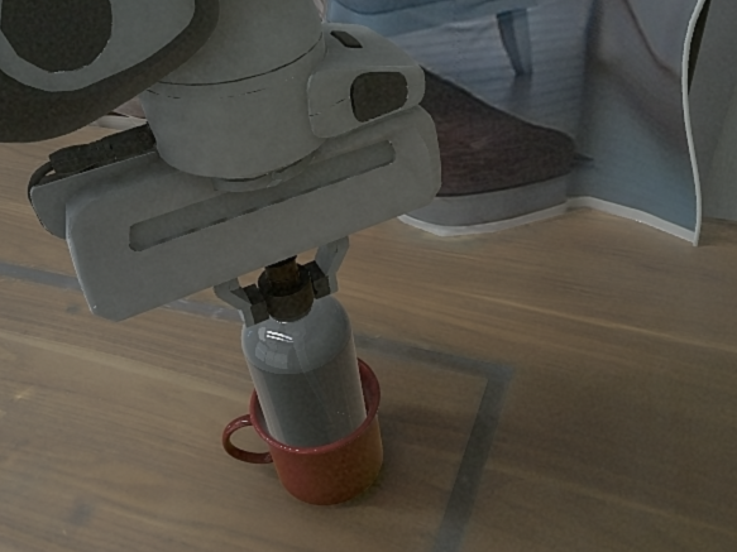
Would you say the red cup at (350, 475) sits under 21 cm away from the camera? True or false?
Answer:
false
quick q: the spot at pixel (510, 288) farther from cam than the spot at pixel (639, 543)? True or false?
Answer:
true
How far from the camera would you say the spot at pixel (387, 402) is? [cm]
Answer:
58.6
